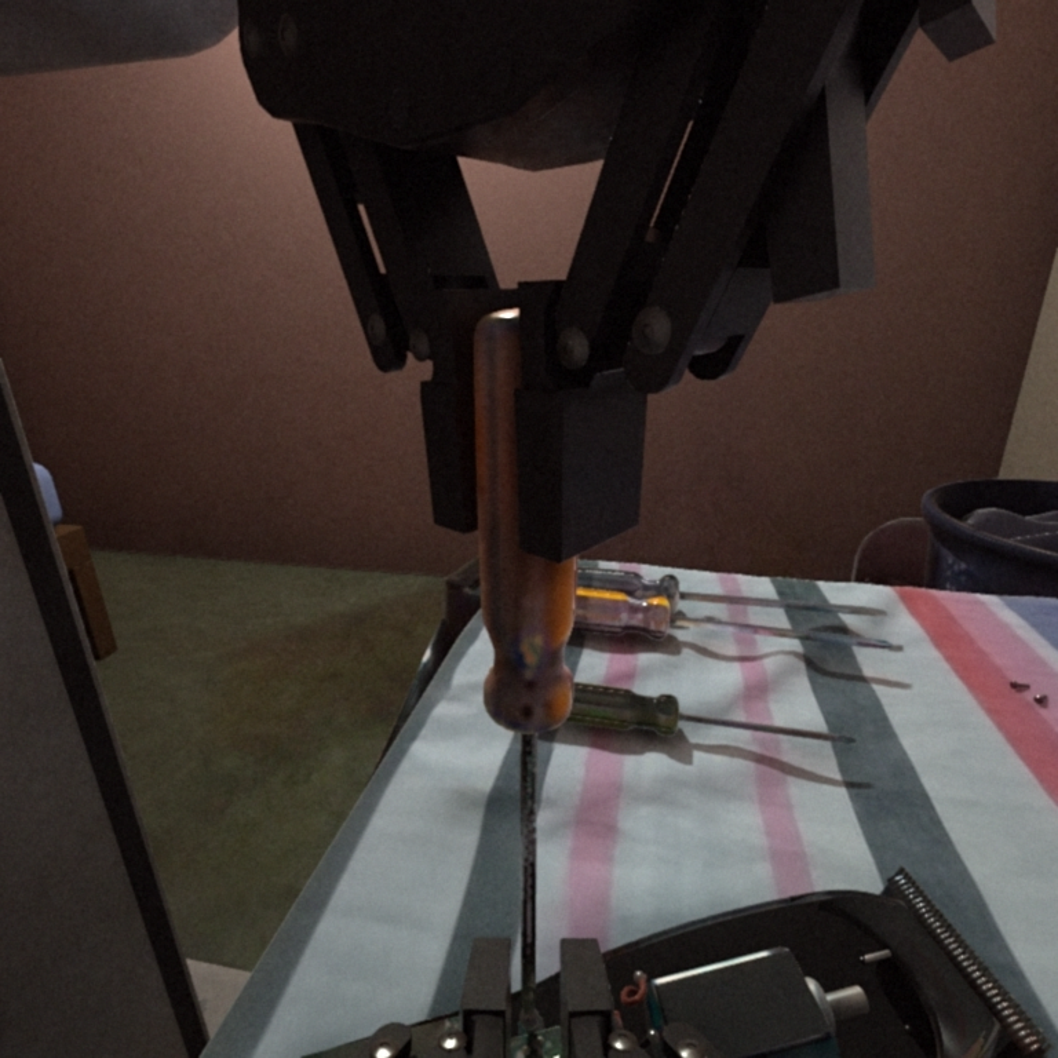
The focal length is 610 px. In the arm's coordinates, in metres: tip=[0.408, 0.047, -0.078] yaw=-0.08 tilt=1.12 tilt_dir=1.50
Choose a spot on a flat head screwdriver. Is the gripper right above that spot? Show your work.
Flat head screwdriver: at (655, 590)
Where the gripper would land: (537, 1039)
Gap right in the image ≈ 0.065 m
Gap up in the image ≈ 0.214 m
Image right, in the arm's axes = (cos(yaw), sin(yaw)) = (cos(-0.08), sin(-0.08)) = (0.997, -0.080)
Image up, in the arm's axes = (-sin(yaw), cos(yaw)) = (0.080, 0.997)
Move = gap right × image right + gap up × image up = 0.065 × (0.997, -0.080) + 0.214 × (0.080, 0.997) = (0.082, 0.208) m
Target = tip + move = (0.408, 0.047) + (0.082, 0.208) = (0.490, 0.255) m
Distance to move = √(0.082² + 0.208²) = 0.224 m
Lined up (within 0.02 m)? 0.224 ≥ 0.02, so no
